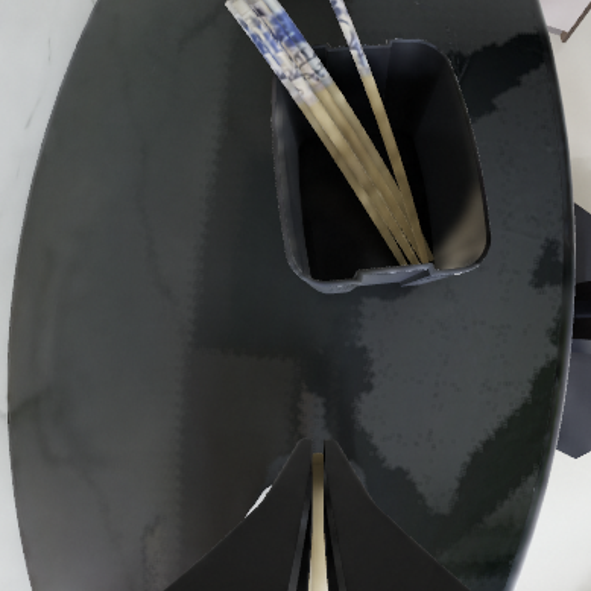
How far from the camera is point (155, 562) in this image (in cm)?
31.7

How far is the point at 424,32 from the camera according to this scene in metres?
0.324

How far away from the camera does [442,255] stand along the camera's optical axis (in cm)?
27.5

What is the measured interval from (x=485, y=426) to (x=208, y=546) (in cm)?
27.2

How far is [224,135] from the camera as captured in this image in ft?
1.105

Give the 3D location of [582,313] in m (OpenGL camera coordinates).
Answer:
(0.694, -0.044, -0.784)

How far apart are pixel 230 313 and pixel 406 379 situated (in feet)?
0.503

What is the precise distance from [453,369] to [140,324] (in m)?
0.270

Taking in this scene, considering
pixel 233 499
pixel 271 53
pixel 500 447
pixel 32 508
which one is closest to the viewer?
pixel 271 53

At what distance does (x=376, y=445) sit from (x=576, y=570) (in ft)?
4.970

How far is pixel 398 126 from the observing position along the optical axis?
30.8 cm

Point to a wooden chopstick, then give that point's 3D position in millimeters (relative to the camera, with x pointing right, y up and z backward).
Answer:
(271, 18), at (-15, 157, -187)

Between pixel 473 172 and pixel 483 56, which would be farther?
pixel 483 56

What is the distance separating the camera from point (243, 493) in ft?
1.026

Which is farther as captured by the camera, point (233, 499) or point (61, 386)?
point (61, 386)

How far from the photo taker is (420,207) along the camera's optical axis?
1.013ft

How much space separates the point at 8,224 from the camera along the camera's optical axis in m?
0.336

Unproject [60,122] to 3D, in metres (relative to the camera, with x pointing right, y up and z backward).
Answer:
(-0.266, 0.193, -0.362)
